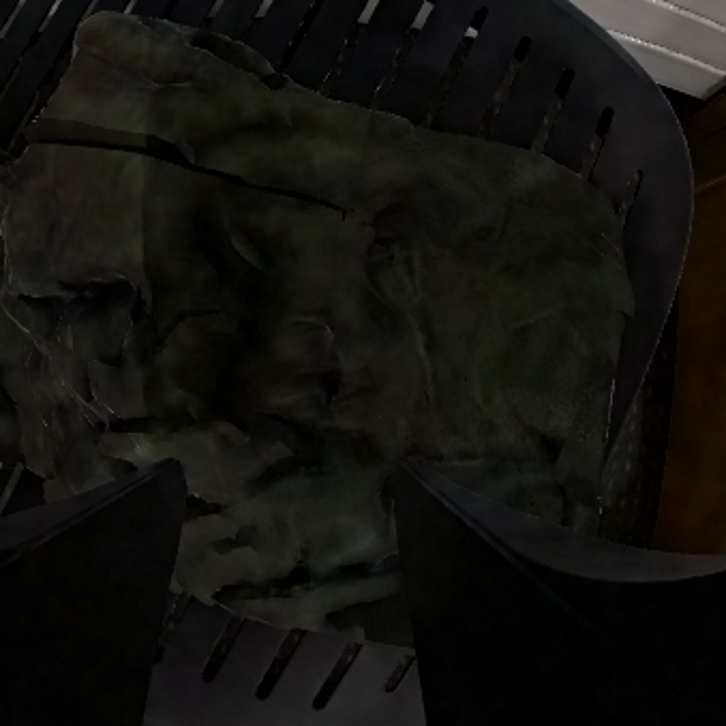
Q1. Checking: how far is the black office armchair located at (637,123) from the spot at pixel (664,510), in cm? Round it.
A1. 55 cm

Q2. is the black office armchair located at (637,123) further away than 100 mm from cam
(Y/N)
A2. Y

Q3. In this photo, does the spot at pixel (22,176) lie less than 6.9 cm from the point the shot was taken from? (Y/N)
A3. N

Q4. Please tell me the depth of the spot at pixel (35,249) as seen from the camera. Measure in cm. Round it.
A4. 17 cm

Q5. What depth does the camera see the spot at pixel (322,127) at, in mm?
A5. 175 mm

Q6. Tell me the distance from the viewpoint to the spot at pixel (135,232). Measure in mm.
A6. 150 mm

